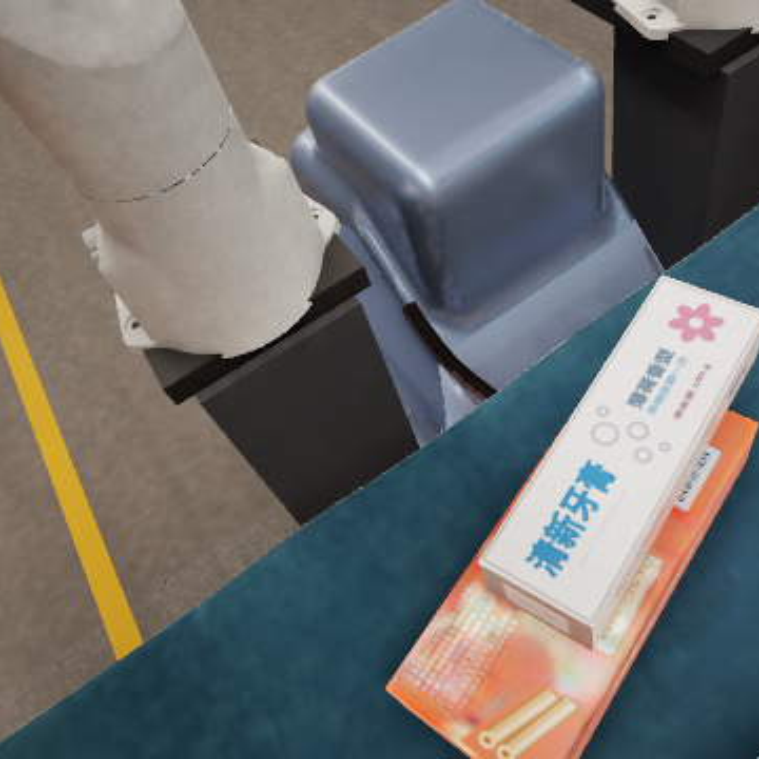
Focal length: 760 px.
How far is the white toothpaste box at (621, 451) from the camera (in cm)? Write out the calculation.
Real size: about 19.7 cm
Edges: (531, 615), (710, 292)
Size in pixels = sqrt((710 - 531)^2 + (615 - 292)^2) = 369 px
Distance from the camera = focal length * real size / size in pixels = 760 * 19.7 / 369 = 40.6 cm
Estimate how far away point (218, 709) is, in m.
0.430
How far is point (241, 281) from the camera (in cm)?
51.5
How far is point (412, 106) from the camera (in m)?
0.642
